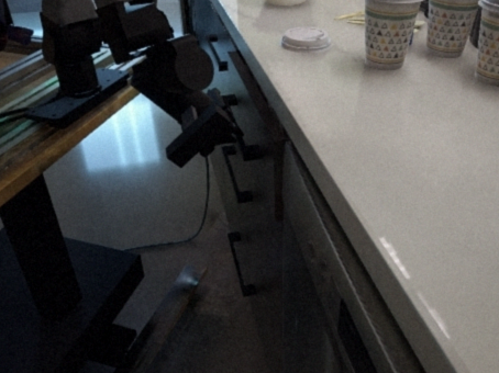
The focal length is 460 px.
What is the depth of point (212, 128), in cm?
58.1
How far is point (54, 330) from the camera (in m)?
1.122
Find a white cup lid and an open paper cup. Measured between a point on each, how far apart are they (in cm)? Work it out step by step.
White cup lid: at (297, 42), depth ≈ 76.9 cm
Open paper cup: at (446, 35), depth ≈ 72.7 cm
Offset across the image ≈ 23.6 cm
Depth offset = 76.9 - 72.7 = 4.2 cm
Straight-line distance = sqrt(offset across the image^2 + depth offset^2) = sqrt(23.6^2 + 4.2^2) = 24.0 cm
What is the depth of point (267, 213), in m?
0.847
